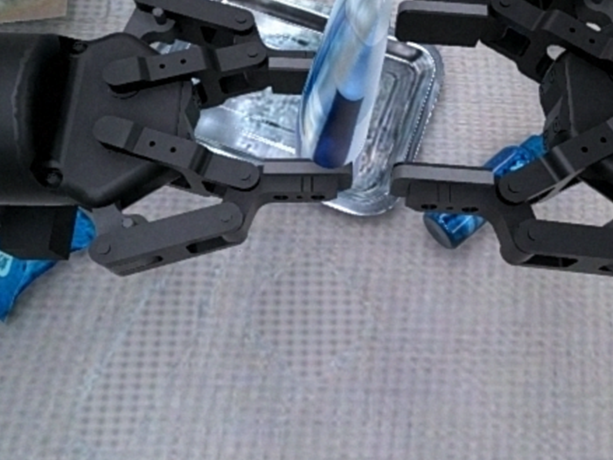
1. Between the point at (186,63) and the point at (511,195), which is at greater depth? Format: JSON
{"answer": "point at (186,63)"}
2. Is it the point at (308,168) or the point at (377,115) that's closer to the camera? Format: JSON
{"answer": "point at (308,168)"}
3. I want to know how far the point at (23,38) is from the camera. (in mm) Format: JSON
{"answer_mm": 245}
